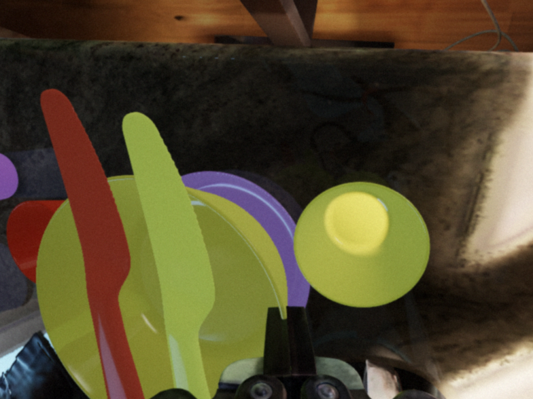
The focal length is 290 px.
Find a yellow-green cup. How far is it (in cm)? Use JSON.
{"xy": [389, 253], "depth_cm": 21.6}
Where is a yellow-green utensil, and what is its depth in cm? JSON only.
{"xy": [190, 287], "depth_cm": 10.5}
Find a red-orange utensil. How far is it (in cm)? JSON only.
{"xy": [120, 389], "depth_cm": 12.0}
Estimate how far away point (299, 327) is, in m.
0.10
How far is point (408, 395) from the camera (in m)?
0.06
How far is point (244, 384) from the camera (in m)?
0.07
